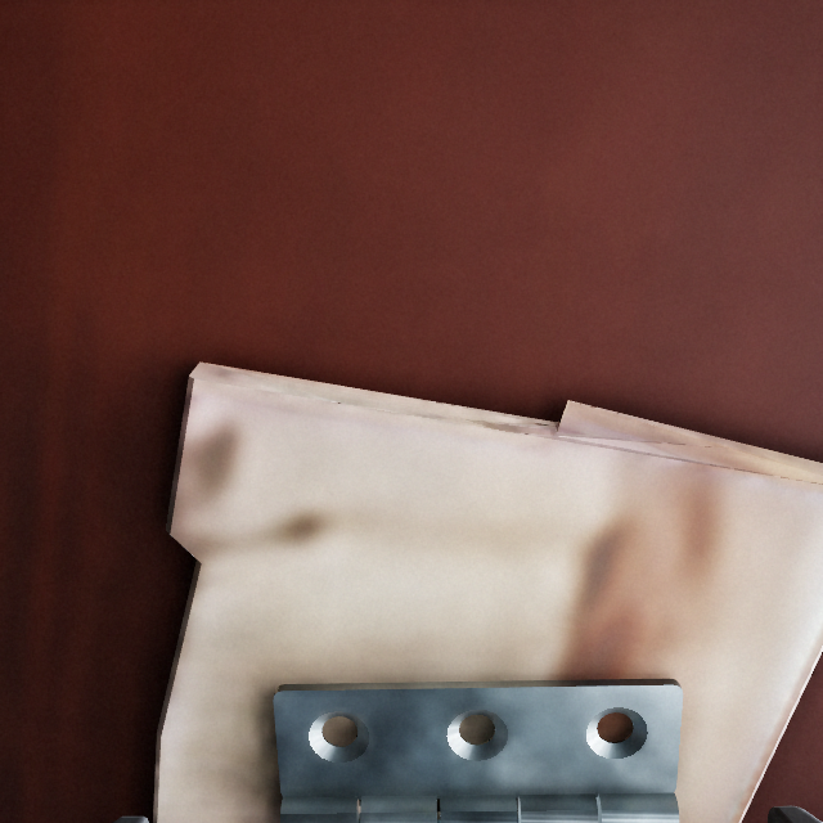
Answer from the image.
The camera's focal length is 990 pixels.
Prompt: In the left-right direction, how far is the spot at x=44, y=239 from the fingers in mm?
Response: 44 mm to the left to line up with the spot at x=44, y=239.

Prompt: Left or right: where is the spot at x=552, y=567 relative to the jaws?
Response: My answer: right.

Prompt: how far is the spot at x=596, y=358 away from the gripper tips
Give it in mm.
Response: Around 55 mm, I'd say.

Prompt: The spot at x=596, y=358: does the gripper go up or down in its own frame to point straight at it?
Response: For pointing at the spot at x=596, y=358, the required vertical shift in the gripper frame is up.

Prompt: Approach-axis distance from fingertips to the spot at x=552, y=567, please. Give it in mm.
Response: I'd say 14 mm.

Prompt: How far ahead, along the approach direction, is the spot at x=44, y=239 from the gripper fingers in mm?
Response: Something like 22 mm.

